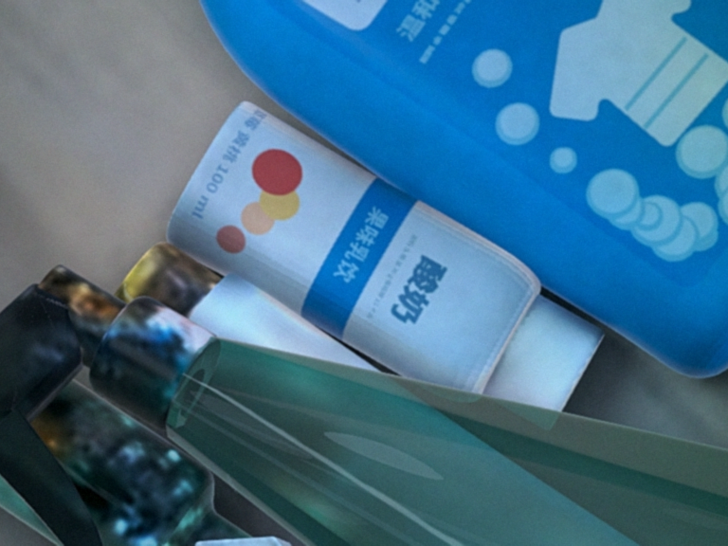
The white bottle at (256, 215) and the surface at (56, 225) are 8 cm apart.
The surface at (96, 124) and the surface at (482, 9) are 13 cm apart.
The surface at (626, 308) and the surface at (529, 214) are 4 cm apart.
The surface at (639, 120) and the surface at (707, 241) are 4 cm apart.
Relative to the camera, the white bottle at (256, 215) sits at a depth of 103 cm.
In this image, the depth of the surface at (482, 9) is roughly 103 cm.
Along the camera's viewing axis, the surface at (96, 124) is 109 cm out.
